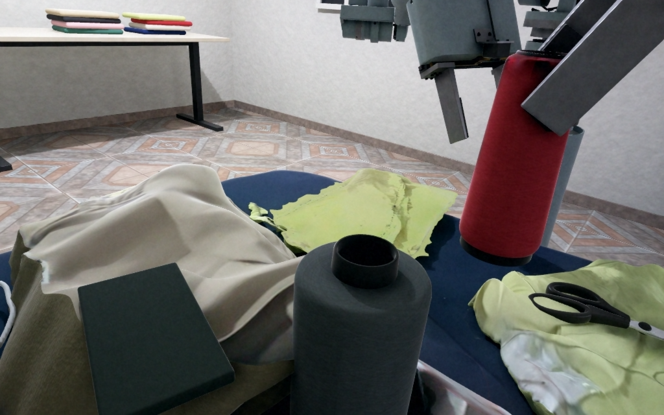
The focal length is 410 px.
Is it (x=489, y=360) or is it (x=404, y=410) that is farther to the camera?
(x=489, y=360)

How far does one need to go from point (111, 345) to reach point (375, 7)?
82.7 cm

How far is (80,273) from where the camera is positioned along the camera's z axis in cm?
33.7

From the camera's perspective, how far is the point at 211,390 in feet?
0.681

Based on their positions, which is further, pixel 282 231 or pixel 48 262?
pixel 282 231

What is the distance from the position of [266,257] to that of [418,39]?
34.4 centimetres

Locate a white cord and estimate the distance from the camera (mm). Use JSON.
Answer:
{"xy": [10, 323], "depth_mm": 346}

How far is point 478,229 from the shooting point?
11.23 inches

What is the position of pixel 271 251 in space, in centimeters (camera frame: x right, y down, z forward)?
(-5.8, 4.2, 39.5)

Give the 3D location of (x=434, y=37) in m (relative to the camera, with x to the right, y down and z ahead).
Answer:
(0.125, -0.207, 0.504)

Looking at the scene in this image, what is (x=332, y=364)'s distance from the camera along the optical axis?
0.201 m

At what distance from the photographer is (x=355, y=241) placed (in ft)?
0.744

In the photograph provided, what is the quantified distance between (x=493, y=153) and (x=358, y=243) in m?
0.112

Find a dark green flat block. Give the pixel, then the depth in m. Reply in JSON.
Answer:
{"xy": [165, 326], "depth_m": 0.238}

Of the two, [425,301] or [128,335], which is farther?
[128,335]

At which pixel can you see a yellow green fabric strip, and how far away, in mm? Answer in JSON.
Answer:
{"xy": [257, 216], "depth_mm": 579}

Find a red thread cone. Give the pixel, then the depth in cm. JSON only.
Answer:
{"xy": [509, 221], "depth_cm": 27.1}

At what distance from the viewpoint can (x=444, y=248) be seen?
0.549 meters

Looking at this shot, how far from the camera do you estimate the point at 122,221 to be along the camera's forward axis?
390mm

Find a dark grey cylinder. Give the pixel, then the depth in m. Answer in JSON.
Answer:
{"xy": [378, 338], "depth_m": 0.191}

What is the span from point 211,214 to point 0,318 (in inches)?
8.29

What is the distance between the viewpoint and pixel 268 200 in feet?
2.128

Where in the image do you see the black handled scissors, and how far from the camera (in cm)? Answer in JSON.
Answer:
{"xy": [600, 313], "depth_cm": 39.6}
